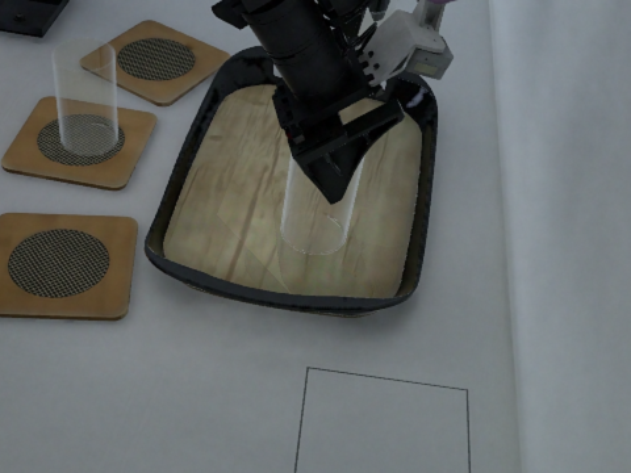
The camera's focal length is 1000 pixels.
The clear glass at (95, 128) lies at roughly 1114 millimetres from the camera.
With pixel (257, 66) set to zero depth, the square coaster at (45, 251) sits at -257 millimetres.
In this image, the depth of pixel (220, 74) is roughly 1252 millimetres.
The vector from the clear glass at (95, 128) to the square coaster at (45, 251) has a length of 169 millimetres.
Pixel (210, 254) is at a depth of 1041 millimetres.
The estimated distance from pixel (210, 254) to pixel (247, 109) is 266 millimetres.
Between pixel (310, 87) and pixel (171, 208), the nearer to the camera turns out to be pixel (310, 87).
